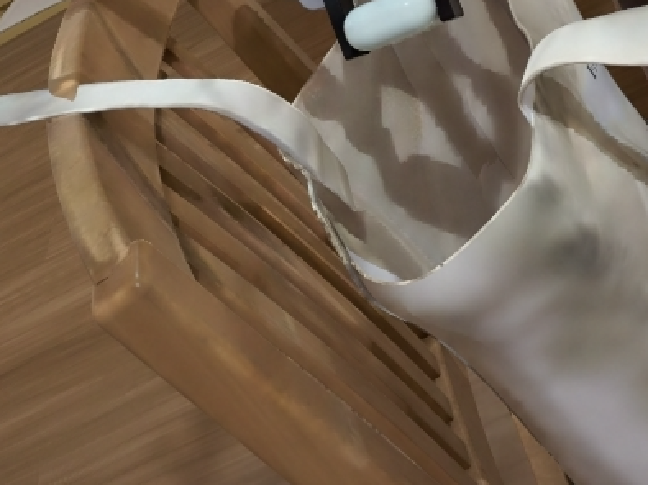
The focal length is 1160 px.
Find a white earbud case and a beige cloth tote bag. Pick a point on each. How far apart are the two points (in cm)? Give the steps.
White earbud case: pixel (376, 23), depth: about 51.9 cm
Beige cloth tote bag: pixel (519, 167), depth: about 80.4 cm
Gap across the image: about 12.2 cm
Depth gap = 80.4 - 51.9 = 28.5 cm
Distance = sqrt(gap across the image^2 + depth gap^2) = sqrt(12.2^2 + 28.5^2) = 31.0 cm
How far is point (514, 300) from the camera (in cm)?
50.1
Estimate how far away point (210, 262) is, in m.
0.592
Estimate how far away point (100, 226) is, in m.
0.489
